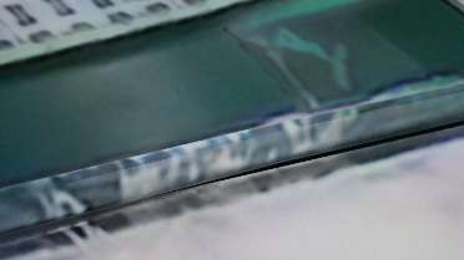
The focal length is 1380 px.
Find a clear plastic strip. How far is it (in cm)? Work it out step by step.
Location: (458, 102)
Endpoints: (271, 124), (280, 162)
Size in pixels = sqrt((280 - 271)^2 + (162 - 124)^2) = 39 px
True size: about 1.3 cm
Depth = focal length * true size / size in pixels = 1380 * 1.3 / 39 = 46.0 cm
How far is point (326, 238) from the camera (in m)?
0.416
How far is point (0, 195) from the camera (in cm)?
40.8
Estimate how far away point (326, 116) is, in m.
0.455
